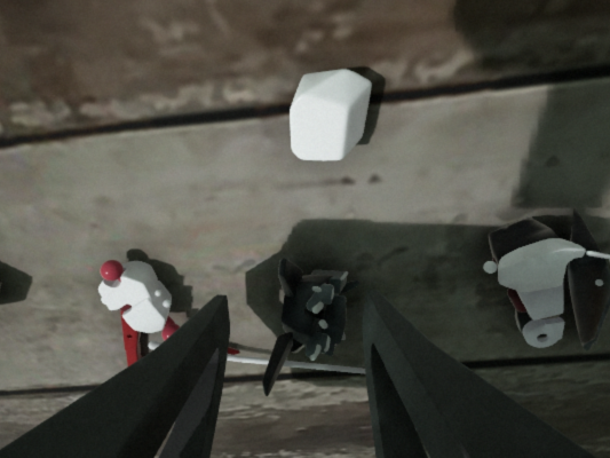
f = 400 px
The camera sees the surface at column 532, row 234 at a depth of 10.4 centimeters.
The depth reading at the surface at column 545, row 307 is 10.9 centimeters.
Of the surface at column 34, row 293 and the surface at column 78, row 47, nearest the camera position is the surface at column 78, row 47.
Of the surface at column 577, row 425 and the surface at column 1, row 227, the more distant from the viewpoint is the surface at column 577, row 425.
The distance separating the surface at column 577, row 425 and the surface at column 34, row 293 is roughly 20.6 centimeters.
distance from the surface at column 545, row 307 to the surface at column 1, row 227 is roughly 15.6 centimeters
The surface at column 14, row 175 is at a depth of 10.8 centimeters.
